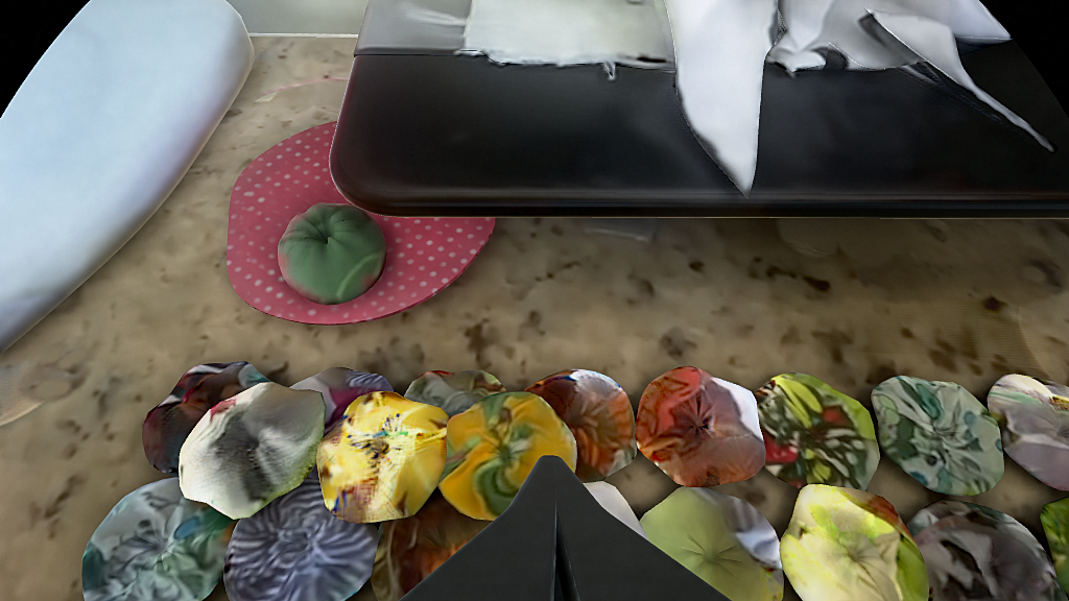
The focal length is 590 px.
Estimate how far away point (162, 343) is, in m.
0.192
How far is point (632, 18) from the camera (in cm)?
17.6
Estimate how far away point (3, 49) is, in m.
0.013
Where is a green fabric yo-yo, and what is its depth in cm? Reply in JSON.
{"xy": [330, 263], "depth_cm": 19.2}
